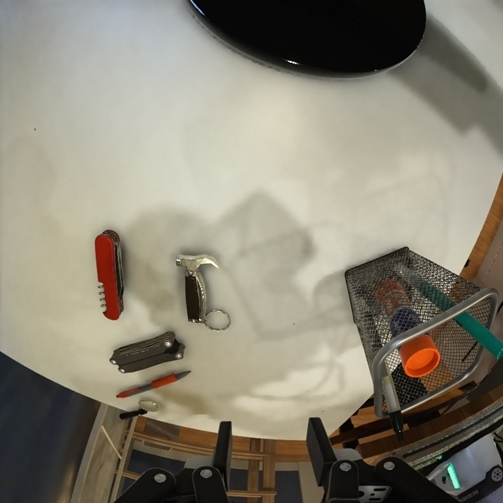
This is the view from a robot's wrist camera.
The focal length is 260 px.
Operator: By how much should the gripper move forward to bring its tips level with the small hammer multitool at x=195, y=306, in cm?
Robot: Around 9.3 cm to go.
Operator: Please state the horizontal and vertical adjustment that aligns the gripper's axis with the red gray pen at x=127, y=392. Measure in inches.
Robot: Move 6.9 in left and 3.5 in down.
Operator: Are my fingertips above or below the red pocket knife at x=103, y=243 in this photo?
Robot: In the photo, the fingertips are below the red pocket knife at x=103, y=243.
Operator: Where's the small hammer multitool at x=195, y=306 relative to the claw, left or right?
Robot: Hmm, left.
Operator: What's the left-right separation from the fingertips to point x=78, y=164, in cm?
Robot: Roughly 15.6 cm left for point x=78, y=164.
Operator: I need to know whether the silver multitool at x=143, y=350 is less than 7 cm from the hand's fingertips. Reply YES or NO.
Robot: NO.
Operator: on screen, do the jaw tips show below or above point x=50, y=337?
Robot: The jaw tips appear below point x=50, y=337 in the photo.
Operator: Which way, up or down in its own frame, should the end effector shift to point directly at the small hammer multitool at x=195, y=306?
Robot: Move the gripper up.
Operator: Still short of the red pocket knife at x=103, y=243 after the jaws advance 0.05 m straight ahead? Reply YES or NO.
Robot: YES.
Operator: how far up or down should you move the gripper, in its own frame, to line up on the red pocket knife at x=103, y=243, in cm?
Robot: Shift 10.9 cm up.
